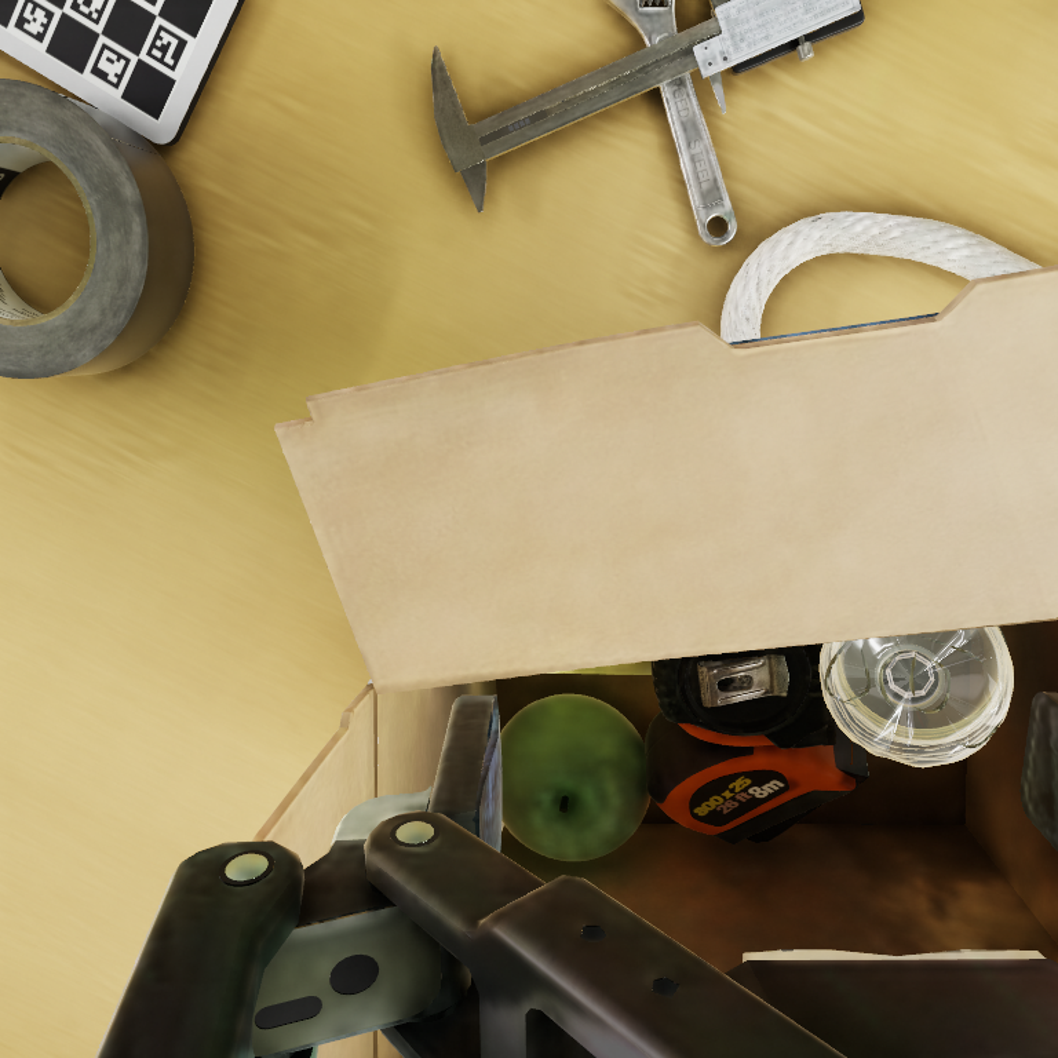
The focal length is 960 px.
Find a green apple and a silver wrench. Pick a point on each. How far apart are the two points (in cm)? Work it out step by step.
Green apple: pixel (573, 780), depth ≈ 41.6 cm
Silver wrench: pixel (699, 154), depth ≈ 42.4 cm
Gap in the image plane ≈ 28.0 cm
Depth gap = 42.4 − 41.6 = 0.8 cm
Straight-line distance = √(gap in the image plane² + depth gap²) = √(28.0² + 0.8²) = 28.0 cm
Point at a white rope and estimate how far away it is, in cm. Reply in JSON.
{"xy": [951, 256], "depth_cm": 41.3}
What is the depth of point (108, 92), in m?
0.441
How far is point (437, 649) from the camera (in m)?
0.237
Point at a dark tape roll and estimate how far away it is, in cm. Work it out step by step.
Pixel: (113, 179)
Edge pixels: (97, 109), (97, 373)
Size in pixels = 373 − 109 = 264 px
Physical size ≈ 11.4 cm
Distance = focal length × physical size / size in pixels = 960 × 11.4 / 264 = 41.5 cm
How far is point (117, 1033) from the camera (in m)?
0.082
